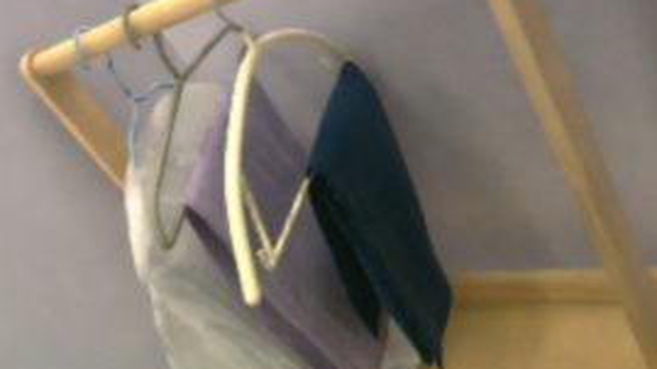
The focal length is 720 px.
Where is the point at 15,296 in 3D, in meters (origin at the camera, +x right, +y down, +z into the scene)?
(-0.363, 0.130, 0.796)

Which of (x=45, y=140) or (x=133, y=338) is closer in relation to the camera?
(x=45, y=140)

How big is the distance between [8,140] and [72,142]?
0.08m

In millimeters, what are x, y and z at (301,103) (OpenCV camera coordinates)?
(-37, -105, 940)

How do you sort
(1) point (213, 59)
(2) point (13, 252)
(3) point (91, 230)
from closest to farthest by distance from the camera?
1. (2) point (13, 252)
2. (3) point (91, 230)
3. (1) point (213, 59)

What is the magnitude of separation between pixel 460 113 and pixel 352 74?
0.13 m

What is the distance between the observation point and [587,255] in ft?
2.97

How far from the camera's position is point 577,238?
2.922ft

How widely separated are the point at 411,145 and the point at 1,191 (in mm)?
492

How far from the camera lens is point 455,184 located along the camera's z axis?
92.0 centimetres

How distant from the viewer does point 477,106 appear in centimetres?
80.6

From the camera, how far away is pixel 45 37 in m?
0.83

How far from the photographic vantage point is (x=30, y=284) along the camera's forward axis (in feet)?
2.66

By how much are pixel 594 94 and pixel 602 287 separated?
0.25 m

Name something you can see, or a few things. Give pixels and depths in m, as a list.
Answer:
- cream hanger (233, 162): 0.524 m
- grey hanger (179, 86): 0.699 m
- dark blue cloth (367, 213): 0.699 m

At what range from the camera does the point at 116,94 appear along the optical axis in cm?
90.6

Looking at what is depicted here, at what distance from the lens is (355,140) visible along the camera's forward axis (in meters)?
0.72
